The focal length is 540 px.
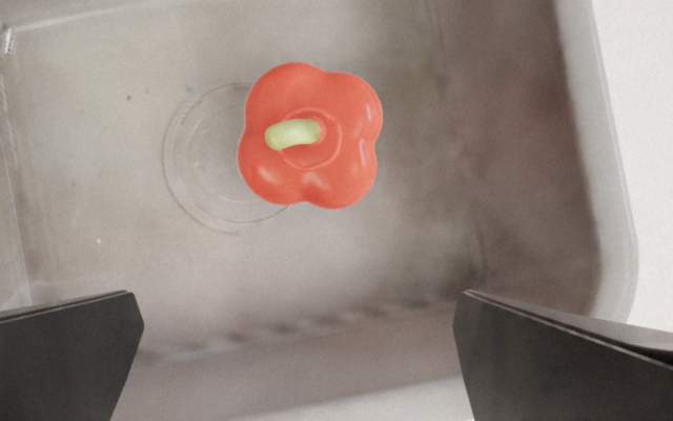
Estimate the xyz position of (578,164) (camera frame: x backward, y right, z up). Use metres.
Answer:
(-0.156, 0.070, 0.013)

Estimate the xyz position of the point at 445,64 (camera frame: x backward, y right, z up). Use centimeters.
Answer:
(-22.0, 4.4, 5.9)

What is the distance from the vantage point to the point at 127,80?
222 mm

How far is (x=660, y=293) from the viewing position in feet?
0.519

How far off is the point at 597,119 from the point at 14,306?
8.58 inches

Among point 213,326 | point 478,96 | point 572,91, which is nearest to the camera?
point 572,91

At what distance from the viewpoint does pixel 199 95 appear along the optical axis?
0.730 ft

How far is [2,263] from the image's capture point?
21.1 cm

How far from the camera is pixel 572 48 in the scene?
0.154 m

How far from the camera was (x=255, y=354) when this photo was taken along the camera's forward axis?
0.211 m

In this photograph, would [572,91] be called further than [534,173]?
No

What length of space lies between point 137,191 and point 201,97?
0.046 meters

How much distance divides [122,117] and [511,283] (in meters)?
0.167

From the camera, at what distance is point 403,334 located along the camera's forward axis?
0.201 m

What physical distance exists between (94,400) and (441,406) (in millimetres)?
94

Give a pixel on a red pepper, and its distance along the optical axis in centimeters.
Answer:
[326, 137], 16.5 centimeters

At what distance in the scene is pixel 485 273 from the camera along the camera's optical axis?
21.9 cm

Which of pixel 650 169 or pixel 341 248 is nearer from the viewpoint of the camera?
pixel 650 169
